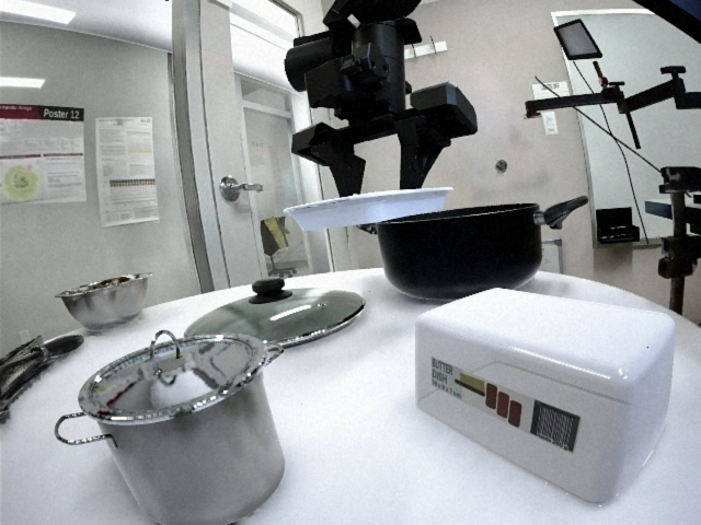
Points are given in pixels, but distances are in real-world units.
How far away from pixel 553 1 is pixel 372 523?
2.13 meters

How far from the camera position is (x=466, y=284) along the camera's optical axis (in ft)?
1.34

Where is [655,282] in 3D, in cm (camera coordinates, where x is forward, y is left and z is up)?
(136.6, -155.7, -10.3)

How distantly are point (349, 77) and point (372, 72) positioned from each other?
0.064ft

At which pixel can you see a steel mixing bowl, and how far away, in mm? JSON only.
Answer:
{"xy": [104, 310], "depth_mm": 491}

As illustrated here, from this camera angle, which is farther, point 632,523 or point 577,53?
point 577,53

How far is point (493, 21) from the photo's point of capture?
1.46 meters

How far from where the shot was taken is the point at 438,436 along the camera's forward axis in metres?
0.18

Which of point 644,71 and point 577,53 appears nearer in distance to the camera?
point 577,53

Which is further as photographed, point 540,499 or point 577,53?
point 577,53

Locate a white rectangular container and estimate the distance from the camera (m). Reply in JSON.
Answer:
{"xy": [599, 427], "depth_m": 0.101}

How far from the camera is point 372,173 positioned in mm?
1901

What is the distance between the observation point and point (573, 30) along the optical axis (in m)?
0.58

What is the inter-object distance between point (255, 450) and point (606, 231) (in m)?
1.84

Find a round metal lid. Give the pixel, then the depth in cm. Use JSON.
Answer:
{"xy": [183, 376], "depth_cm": 14.0}

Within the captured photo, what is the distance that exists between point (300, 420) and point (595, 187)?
177.9 centimetres

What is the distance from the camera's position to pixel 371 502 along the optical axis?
0.14 meters

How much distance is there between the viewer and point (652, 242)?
1.33 m

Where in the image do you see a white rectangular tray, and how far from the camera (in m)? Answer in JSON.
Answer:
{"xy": [321, 217], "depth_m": 0.275}

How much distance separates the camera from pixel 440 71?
1.63 m

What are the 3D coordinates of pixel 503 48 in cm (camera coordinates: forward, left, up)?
(147.4, -77.0, 108.0)
